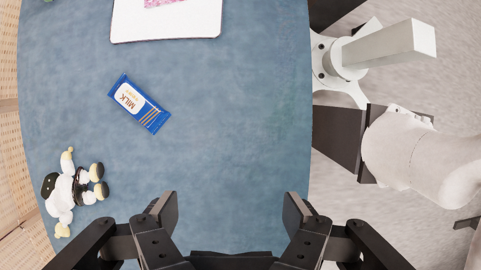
end effector tip to the white board near 132,23 distance - 17 inches.
TCP-closest the point at 444,191 or the blue cookie pack near 121,94 - The point at 444,191.
the point at 216,15 sideways distance from gripper - 1 inch to the left.
Wrist-cam up/down from the gripper axis toward the point at 216,15 - Up.
TCP to the point at 216,15 along tool axis - 12 inches.
